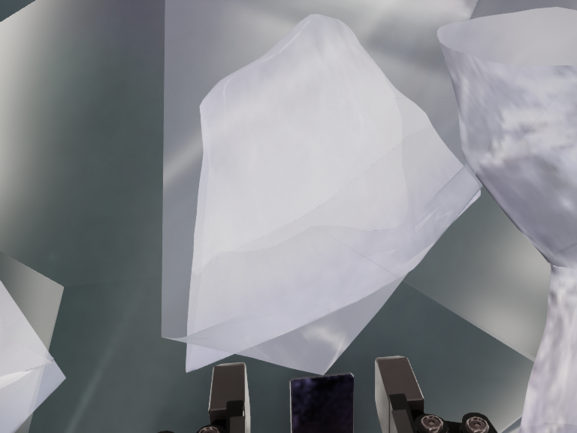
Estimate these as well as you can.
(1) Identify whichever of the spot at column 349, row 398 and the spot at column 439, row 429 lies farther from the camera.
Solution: The spot at column 349, row 398.
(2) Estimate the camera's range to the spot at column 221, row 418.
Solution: About 15.9 cm.
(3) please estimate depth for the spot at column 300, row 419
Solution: About 18.3 cm.
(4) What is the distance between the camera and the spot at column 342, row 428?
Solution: About 18.6 cm.
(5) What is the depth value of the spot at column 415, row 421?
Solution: About 15.3 cm.
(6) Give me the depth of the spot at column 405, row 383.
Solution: About 16.6 cm.
